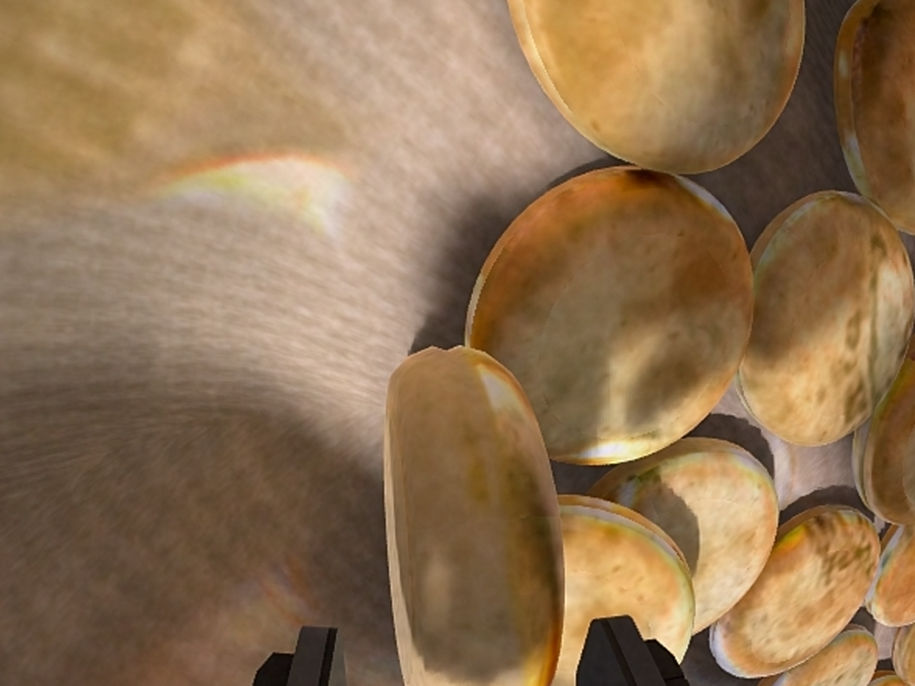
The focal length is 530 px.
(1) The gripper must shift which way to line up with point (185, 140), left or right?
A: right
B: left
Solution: B
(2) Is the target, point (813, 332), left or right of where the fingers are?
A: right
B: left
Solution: A
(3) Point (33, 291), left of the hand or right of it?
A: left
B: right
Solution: A
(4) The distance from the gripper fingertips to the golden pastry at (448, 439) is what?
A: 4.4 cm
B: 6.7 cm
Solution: A
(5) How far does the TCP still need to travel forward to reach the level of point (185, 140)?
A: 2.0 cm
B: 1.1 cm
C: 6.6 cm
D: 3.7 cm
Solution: D
